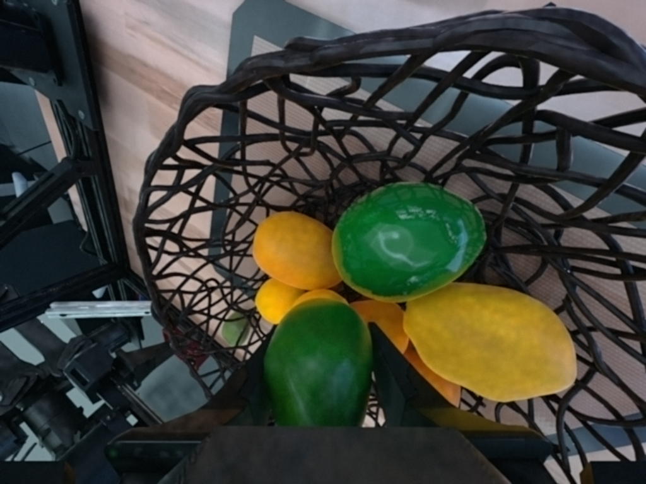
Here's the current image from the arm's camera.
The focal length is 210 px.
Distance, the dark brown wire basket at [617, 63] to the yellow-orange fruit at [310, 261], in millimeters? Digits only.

138

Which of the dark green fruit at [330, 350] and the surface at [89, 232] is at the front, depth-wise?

dark green fruit at [330, 350]

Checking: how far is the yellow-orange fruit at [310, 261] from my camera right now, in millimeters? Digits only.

152

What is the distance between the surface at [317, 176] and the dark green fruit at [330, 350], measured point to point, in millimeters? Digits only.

142

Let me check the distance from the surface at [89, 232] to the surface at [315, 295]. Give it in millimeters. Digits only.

564

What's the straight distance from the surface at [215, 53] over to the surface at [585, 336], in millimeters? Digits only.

327

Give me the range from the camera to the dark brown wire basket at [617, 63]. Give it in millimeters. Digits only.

35

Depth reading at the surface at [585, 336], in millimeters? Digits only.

116

